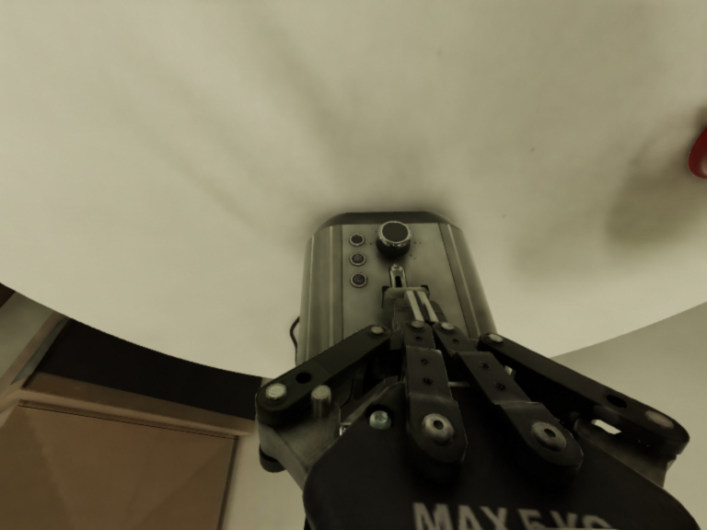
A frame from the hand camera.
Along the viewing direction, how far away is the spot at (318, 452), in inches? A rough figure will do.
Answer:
3 in
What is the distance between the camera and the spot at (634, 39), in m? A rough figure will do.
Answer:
0.16 m
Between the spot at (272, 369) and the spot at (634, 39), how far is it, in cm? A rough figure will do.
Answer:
58 cm
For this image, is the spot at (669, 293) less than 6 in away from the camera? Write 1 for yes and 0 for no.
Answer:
0
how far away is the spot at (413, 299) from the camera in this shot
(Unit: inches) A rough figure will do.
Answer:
6 in
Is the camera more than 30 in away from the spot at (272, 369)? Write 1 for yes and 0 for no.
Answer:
0
